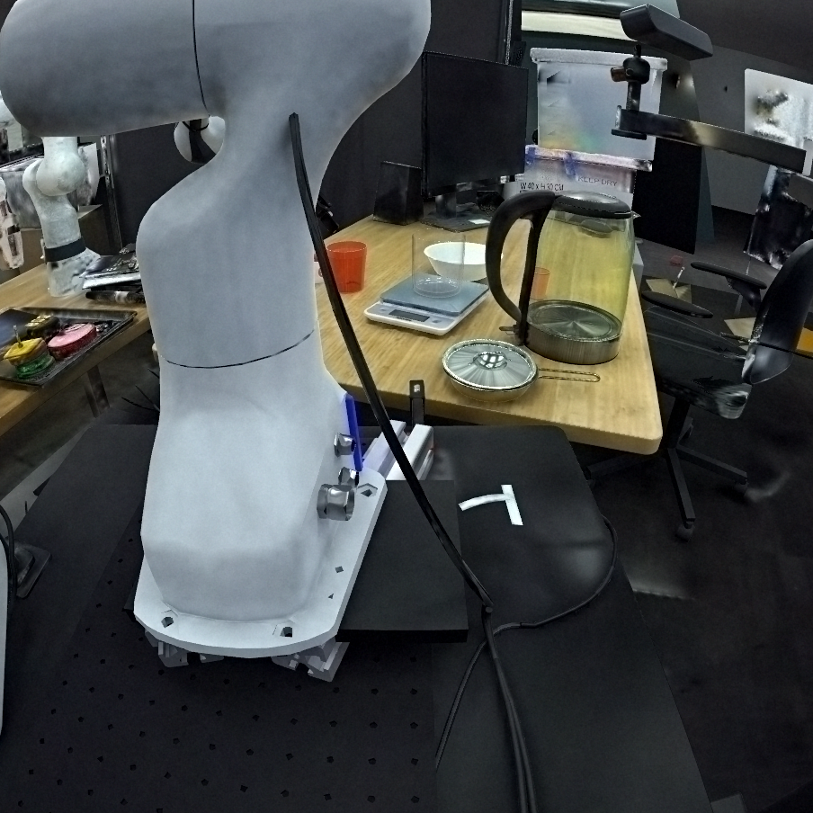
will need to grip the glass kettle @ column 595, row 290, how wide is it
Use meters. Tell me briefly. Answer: 0.21 m wide.
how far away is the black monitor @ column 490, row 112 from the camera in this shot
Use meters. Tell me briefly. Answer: I'd estimate 1.27 m.
